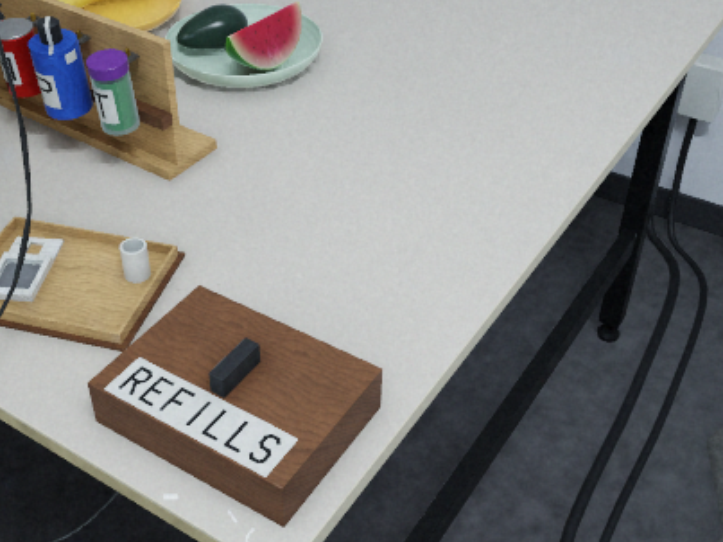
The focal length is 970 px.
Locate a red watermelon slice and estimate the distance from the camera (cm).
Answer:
[250, 43], 114.4 cm

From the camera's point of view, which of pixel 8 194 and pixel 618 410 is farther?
pixel 618 410

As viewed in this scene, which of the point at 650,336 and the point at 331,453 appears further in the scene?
the point at 650,336

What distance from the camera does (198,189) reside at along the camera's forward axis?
1001 millimetres

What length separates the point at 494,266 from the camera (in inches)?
36.00

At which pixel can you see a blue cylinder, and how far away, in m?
(42,43), 0.939 m

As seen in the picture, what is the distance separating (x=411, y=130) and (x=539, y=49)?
0.852 feet

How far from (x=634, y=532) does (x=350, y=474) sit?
977 millimetres

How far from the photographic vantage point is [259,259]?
91.6 cm

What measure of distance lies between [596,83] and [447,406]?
0.75 m

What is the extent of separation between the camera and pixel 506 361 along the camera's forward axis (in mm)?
1842

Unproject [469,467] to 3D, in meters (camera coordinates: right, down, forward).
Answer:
(0.143, 0.262, 1.313)

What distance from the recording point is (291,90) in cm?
115.7

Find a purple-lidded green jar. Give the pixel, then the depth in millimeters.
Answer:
[112,69], 907 millimeters

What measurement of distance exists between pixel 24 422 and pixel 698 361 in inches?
55.61

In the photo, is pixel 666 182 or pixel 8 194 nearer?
pixel 8 194

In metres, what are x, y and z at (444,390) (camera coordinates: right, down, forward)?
(0.150, 0.217, 1.783)

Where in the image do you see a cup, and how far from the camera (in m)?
(135, 257), 0.861 m

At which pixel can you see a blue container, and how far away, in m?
(69,104), 0.969 m

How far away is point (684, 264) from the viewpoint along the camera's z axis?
2068mm

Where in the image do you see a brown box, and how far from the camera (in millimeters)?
(261, 444), 691 millimeters

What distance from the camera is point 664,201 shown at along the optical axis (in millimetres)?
2165

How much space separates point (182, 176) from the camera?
1.02 metres
